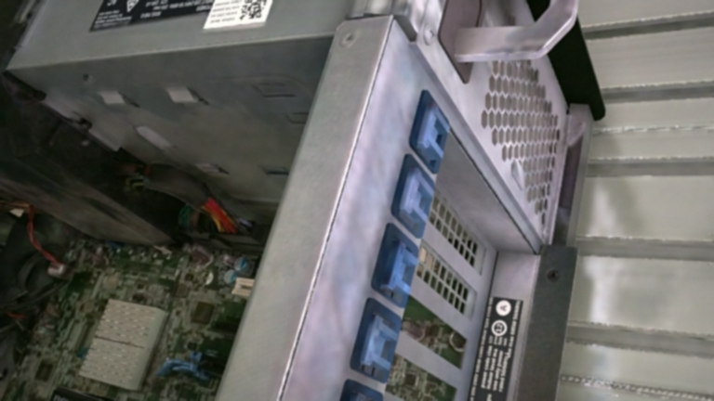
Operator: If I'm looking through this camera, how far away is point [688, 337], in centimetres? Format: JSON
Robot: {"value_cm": 27.2}
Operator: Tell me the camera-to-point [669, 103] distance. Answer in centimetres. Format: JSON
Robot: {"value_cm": 30.8}
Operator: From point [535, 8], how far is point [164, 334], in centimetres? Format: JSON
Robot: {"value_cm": 25.2}
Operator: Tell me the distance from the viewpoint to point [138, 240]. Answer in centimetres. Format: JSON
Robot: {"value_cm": 35.7}
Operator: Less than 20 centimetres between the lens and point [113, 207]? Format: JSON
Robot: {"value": false}
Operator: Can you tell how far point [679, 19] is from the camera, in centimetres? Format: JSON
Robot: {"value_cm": 32.8}
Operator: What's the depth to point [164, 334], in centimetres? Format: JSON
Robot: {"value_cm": 36.0}
